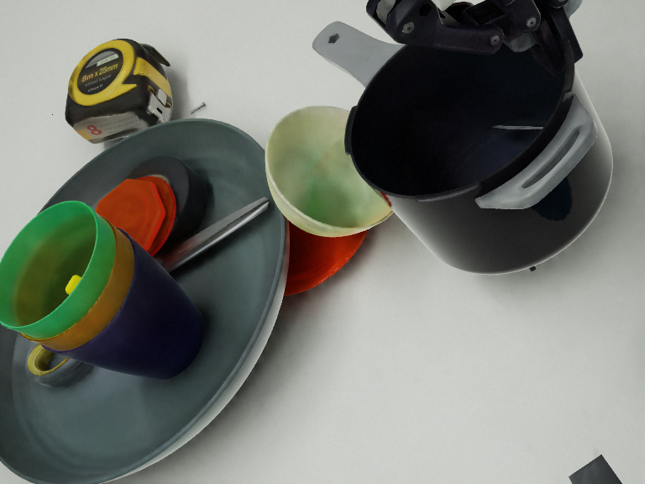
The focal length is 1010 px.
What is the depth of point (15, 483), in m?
0.644
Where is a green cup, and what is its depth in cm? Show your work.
Pixel: (62, 244)
Edge pixels: (14, 330), (94, 210)
Span in the image = √((94 − 14)² + (330 − 210)²) = 144 px
True span ≈ 7.7 cm
Depth = focal length × true span / span in the image = 1010 × 7.7 / 144 = 54.0 cm
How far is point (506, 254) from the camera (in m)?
0.483
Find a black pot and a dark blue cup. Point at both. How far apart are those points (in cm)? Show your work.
Black pot: at (505, 169), depth ≈ 43.8 cm
Dark blue cup: at (150, 330), depth ≈ 55.8 cm
Gap in the image plane ≈ 19.2 cm
Depth gap = 55.8 − 43.8 = 12.0 cm
Straight-line distance = √(gap in the image plane² + depth gap²) = √(19.2² + 12.0²) = 22.6 cm
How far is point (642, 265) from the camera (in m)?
0.506
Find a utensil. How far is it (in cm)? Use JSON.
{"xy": [220, 229], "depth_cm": 62.8}
